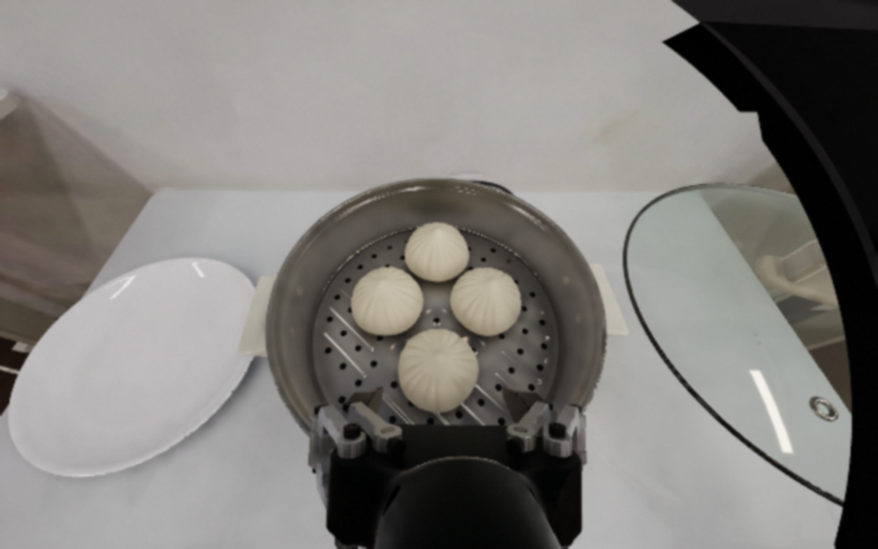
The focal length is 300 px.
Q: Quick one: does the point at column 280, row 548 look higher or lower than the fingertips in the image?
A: Lower
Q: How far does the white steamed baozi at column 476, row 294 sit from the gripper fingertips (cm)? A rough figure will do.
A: Approx. 11 centimetres
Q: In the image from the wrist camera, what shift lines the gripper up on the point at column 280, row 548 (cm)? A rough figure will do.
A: 18 centimetres to the left, 22 centimetres down
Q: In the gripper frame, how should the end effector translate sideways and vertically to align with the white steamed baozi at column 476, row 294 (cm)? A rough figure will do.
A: 4 centimetres to the right, 7 centimetres up
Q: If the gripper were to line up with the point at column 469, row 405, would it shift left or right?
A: Right
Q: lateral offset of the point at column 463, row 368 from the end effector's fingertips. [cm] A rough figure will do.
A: 2 centimetres to the right
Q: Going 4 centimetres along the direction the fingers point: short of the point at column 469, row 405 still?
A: Yes
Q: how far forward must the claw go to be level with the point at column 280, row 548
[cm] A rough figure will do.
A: Approx. 13 centimetres
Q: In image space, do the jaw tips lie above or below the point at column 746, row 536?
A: Above
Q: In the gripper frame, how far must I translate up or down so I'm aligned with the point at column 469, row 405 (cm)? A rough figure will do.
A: 4 centimetres down
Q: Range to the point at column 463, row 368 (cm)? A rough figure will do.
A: Approx. 27 centimetres
